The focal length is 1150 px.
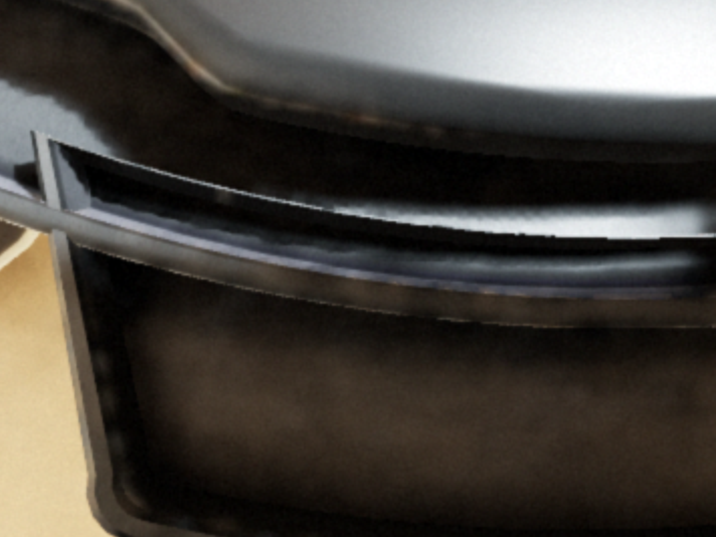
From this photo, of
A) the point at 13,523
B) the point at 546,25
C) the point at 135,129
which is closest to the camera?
the point at 546,25

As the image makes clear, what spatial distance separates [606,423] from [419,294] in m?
0.022

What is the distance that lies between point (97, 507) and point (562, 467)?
0.038m

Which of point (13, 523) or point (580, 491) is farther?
point (13, 523)

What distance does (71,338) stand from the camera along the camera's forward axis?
82 mm

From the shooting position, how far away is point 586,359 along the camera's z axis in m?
0.095

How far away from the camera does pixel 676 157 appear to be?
0.261 feet

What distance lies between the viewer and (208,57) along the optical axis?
0.071 m

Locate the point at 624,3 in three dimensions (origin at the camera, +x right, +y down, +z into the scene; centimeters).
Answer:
(1.6, -1.6, 7.2)

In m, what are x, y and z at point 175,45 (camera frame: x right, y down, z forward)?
(-0.012, -0.014, 0.073)

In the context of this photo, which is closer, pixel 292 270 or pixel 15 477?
pixel 292 270

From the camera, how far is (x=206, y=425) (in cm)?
9.3

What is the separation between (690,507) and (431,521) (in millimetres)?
21

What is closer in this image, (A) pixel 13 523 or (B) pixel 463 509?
(B) pixel 463 509

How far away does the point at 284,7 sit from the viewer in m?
0.071

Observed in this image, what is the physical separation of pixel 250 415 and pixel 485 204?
0.085 ft

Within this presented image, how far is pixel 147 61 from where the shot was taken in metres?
0.094

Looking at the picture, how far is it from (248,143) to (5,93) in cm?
2.0

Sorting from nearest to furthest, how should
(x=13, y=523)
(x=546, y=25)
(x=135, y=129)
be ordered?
(x=546, y=25)
(x=135, y=129)
(x=13, y=523)

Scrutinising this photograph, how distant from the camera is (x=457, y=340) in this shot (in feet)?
0.311

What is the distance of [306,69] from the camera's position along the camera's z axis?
0.071 m

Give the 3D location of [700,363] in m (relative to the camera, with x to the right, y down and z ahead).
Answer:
(0.028, 0.008, 0.096)
